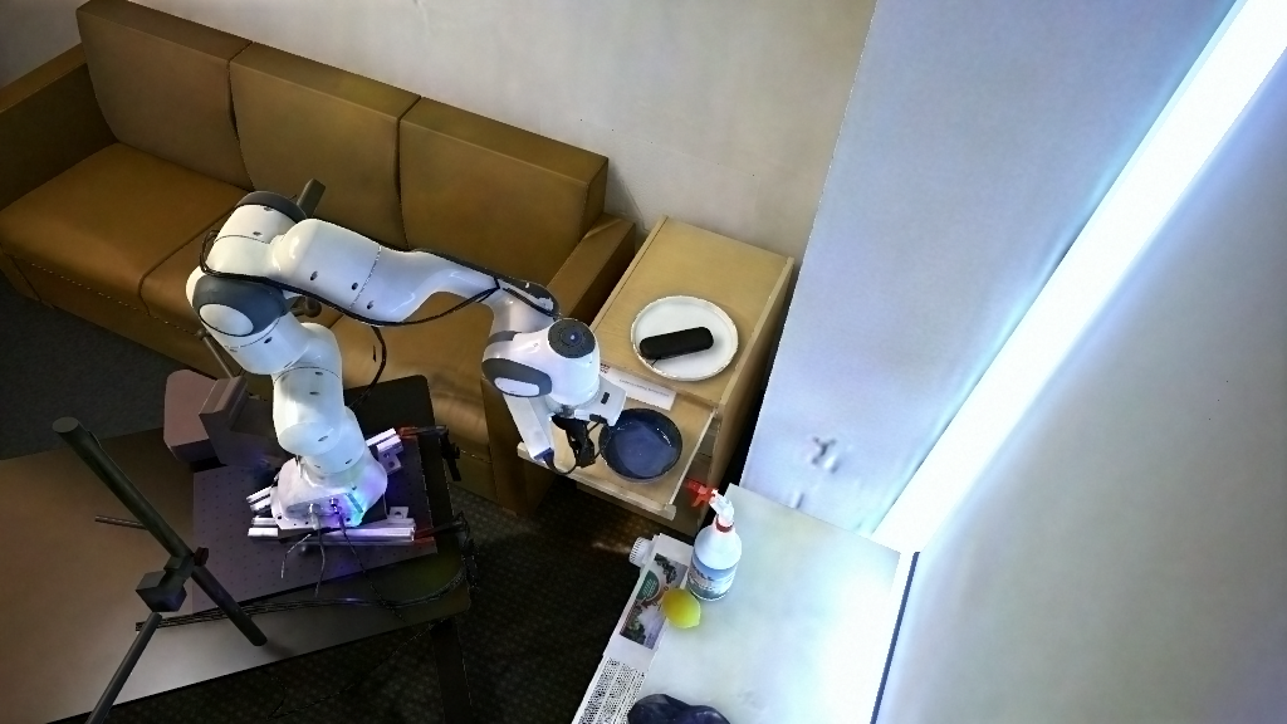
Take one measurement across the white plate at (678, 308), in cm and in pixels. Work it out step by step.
Real size ~ 26.6 cm
Opposite edges: (630, 338), (737, 338)
Size in pixels = 737 - 630 = 107 px
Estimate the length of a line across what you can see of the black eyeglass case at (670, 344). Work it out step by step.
Real size ~ 18.2 cm
Opposite edges: (641, 353), (711, 333)
Size in pixels = sqrt((711 - 641)**2 + (353 - 333)**2) = 73 px
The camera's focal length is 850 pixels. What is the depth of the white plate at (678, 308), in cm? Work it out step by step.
Depth = focal length * real size / size in pixels = 850 * 26.6 / 107 = 211.3 cm
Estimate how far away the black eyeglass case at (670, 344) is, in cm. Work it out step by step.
Depth = focal length * real size / size in pixels = 850 * 18.2 / 73 = 211.9 cm
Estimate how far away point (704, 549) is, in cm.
152.3
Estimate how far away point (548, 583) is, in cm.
246.5
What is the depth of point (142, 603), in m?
1.62
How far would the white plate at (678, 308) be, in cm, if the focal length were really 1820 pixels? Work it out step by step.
Depth = focal length * real size / size in pixels = 1820 * 26.6 / 107 = 452.4 cm
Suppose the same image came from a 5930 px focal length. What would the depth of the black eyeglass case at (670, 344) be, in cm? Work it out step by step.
Depth = focal length * real size / size in pixels = 5930 * 18.2 / 73 = 1478.4 cm
